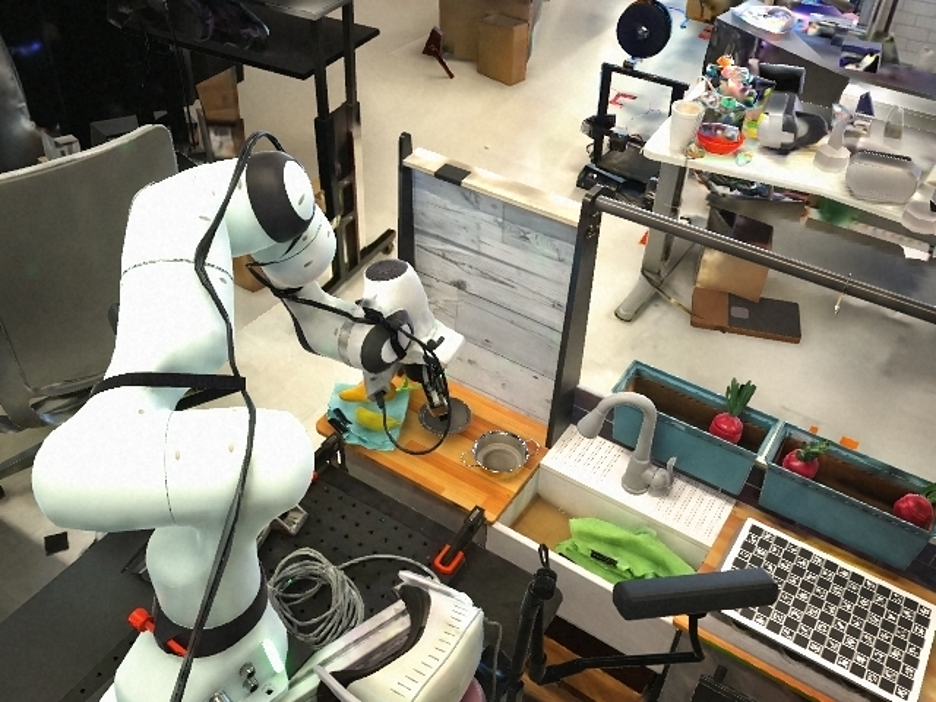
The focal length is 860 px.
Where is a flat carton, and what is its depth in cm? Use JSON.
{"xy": [774, 316], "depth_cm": 275.4}
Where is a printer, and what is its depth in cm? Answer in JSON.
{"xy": [628, 176], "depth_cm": 328.6}
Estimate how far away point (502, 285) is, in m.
1.48
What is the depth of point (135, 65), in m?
2.64
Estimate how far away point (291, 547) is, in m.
1.21
